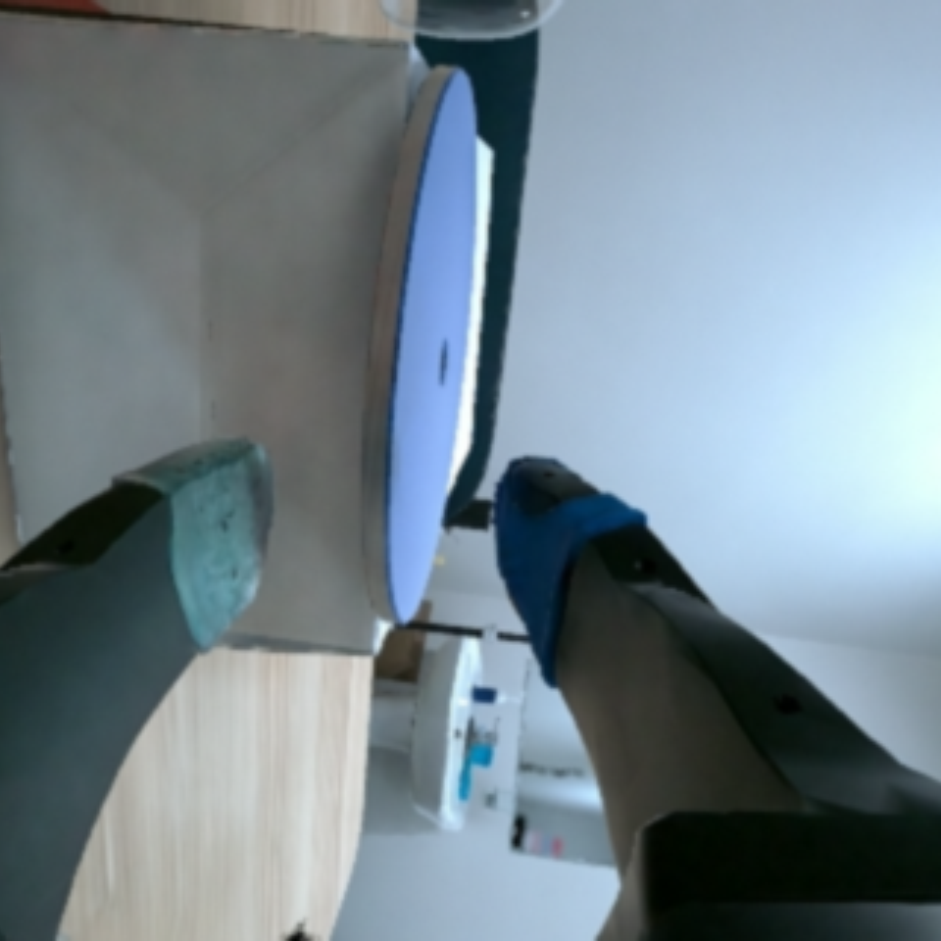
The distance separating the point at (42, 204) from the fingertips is 7.7 centimetres.
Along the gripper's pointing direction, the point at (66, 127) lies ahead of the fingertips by 3.6 centimetres.
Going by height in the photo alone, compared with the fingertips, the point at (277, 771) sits lower.
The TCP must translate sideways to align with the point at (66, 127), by 5.5 centimetres to the left.
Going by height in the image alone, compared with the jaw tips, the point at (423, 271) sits higher.
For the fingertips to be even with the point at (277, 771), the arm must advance 10.0 centimetres.
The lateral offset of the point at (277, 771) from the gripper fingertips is 8.2 centimetres to the left.
